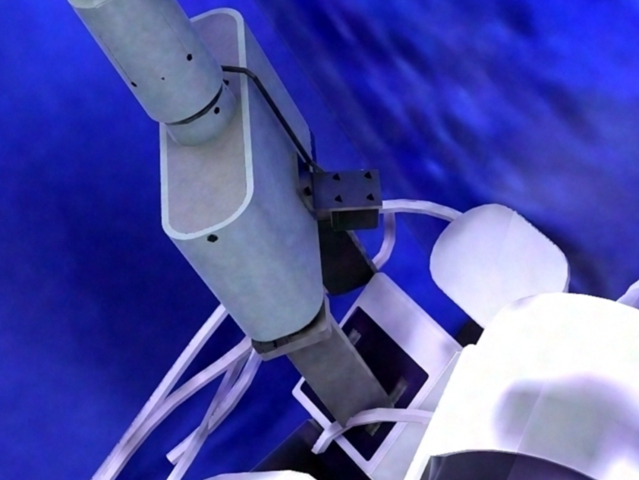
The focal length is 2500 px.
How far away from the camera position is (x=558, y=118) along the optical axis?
48.52 inches

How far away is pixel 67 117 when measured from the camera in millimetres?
1308

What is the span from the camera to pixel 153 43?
116.2cm

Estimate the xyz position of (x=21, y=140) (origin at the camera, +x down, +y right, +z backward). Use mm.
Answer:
(-51, -153, -1292)

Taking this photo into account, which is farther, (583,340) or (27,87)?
(27,87)

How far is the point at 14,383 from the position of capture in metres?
1.329

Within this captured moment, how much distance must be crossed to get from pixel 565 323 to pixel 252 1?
0.309m

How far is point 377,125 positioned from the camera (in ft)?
4.587

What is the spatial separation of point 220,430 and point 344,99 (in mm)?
203

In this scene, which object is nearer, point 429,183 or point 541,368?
point 541,368

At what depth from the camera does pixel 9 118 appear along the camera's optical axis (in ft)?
4.212

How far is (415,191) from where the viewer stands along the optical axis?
4.725ft

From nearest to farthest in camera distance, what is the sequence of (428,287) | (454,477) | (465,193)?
(454,477) < (465,193) < (428,287)

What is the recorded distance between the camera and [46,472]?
1359 millimetres

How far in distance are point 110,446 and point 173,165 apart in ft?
0.770

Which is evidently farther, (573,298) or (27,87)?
(27,87)

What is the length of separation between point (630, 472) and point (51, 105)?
37.5 centimetres

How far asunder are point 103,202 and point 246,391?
166 millimetres

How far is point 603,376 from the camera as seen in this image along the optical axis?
1.138 m

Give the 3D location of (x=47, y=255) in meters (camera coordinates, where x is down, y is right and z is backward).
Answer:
(0.008, -0.143, -1.322)

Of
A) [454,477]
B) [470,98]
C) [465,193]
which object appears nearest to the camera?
[454,477]

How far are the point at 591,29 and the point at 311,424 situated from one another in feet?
1.096

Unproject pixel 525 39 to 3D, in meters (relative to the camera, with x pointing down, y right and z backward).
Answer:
(-0.095, 0.098, -1.186)
